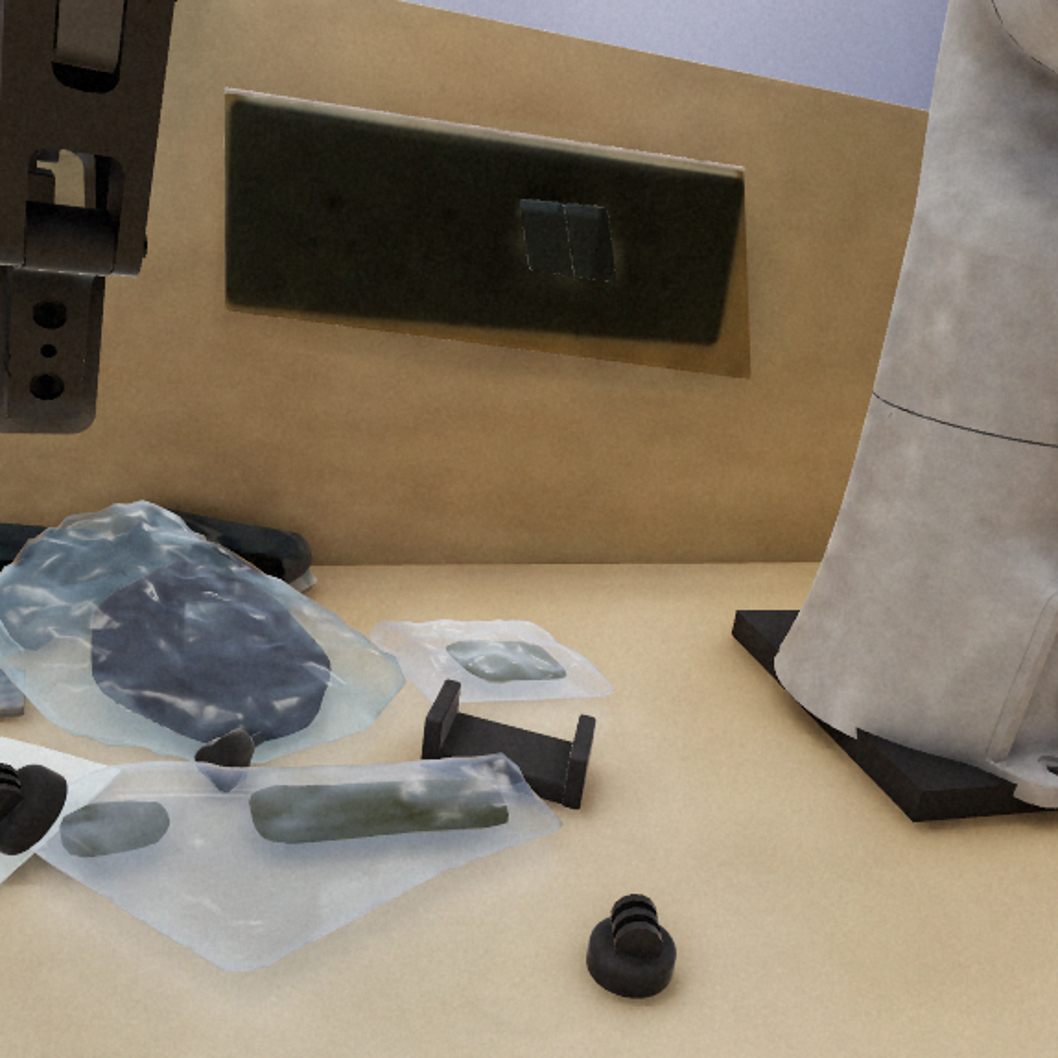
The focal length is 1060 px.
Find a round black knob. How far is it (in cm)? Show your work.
Position in the image: (24, 791)
Edge pixels: (16, 769), (16, 854)
Apparent size = 854 - 769 = 85 px
Actual size: about 2.6 cm
Distance from the camera = focal length * actual size / apparent size = 1060 * 2.6 / 85 = 32.4 cm
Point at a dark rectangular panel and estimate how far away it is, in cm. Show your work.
Position in the image: (570, 216)
Edge pixels: (225, 198), (748, 267)
Apparent size = sqrt((748 - 225)^2 + (267 - 198)^2) = 528 px
Actual size: about 28.2 cm
Distance from the camera = focal length * actual size / apparent size = 1060 * 28.2 / 528 = 56.6 cm
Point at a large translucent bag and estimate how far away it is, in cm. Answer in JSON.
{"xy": [142, 618], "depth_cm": 42.2}
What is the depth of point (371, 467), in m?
0.571
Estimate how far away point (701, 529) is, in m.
0.666
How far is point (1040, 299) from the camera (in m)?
0.401
